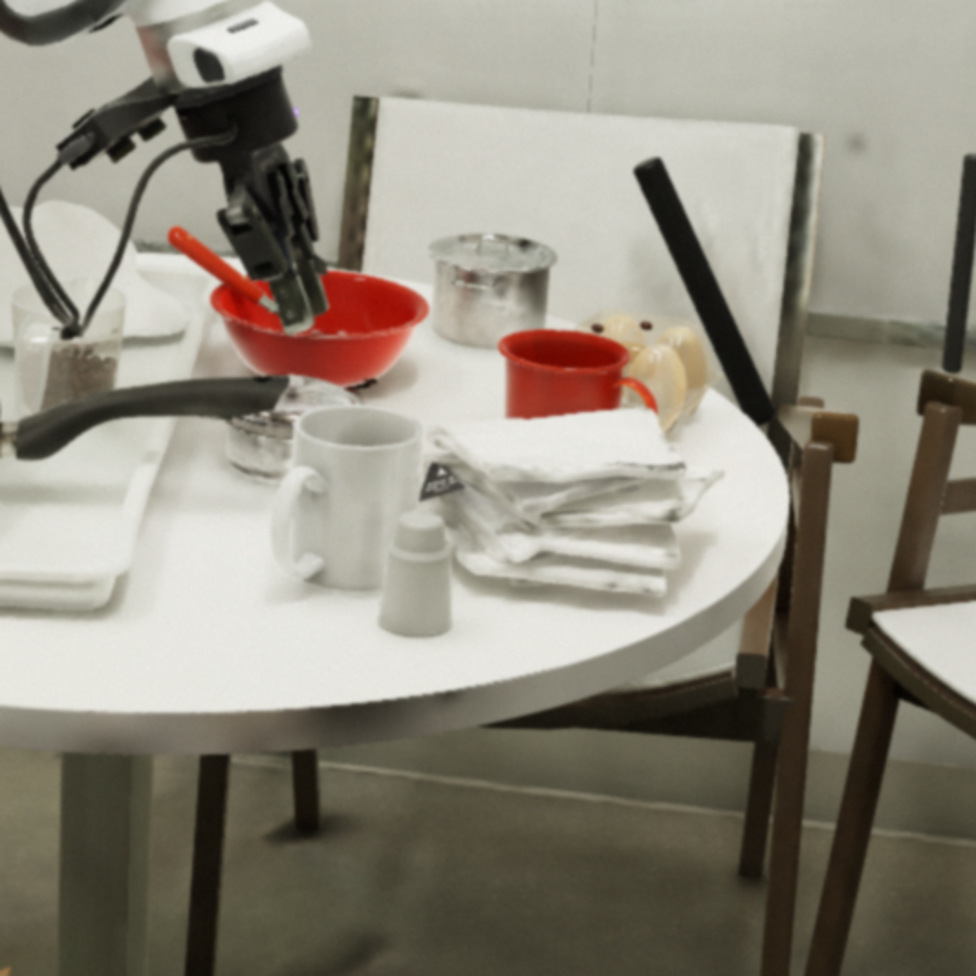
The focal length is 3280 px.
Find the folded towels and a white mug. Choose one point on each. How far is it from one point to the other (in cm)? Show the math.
Folded towels: pixel (526, 456), depth ≈ 208.6 cm
White mug: pixel (348, 509), depth ≈ 204.2 cm
Offset in the image plane ≈ 11.6 cm
Depth offset = 208.6 - 204.2 = 4.4 cm
Straight-line distance = √(offset in the image plane² + depth offset²) = √(11.6² + 4.4²) = 12.4 cm
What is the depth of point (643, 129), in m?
3.120
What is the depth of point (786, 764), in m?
2.806
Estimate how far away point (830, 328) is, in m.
3.213
